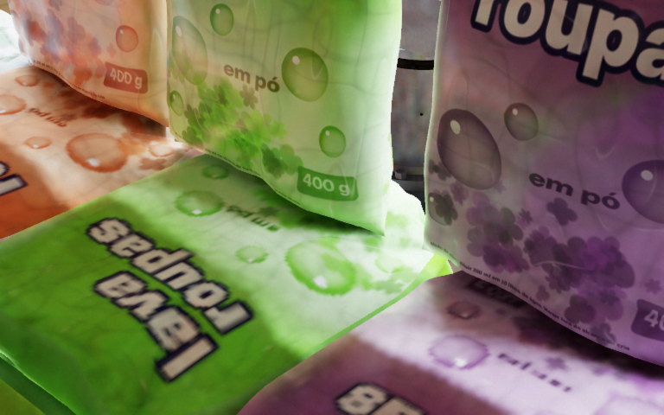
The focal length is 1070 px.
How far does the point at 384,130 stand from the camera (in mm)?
415

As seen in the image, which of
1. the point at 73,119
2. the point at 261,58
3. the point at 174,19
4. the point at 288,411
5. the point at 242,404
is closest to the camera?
the point at 288,411

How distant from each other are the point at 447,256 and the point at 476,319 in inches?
1.29

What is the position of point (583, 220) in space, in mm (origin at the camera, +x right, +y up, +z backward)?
(81, -4, -343)

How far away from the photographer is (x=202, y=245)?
417 mm

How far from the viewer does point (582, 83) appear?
1.055 ft

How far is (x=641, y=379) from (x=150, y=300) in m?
0.17

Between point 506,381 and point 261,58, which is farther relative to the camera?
point 261,58

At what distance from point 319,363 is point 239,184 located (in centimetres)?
13.0

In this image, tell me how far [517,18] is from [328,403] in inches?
5.28

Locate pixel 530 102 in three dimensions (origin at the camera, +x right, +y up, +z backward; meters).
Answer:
(0.062, 0.033, -0.334)

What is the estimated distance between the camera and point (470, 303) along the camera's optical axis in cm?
38.2

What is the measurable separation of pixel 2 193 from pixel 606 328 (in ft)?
0.85

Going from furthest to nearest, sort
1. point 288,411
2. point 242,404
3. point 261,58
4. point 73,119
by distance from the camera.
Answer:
point 73,119 → point 261,58 → point 242,404 → point 288,411

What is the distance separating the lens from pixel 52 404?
0.36 metres

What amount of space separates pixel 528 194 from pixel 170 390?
13.6 cm

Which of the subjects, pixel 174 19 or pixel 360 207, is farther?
pixel 174 19

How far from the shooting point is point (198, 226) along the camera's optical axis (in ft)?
1.41

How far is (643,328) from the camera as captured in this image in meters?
0.34

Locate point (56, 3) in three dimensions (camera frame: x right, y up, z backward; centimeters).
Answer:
(-13.3, 9.9, -51.4)

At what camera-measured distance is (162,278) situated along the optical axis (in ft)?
1.30

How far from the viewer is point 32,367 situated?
361 millimetres

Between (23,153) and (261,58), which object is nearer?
(261,58)
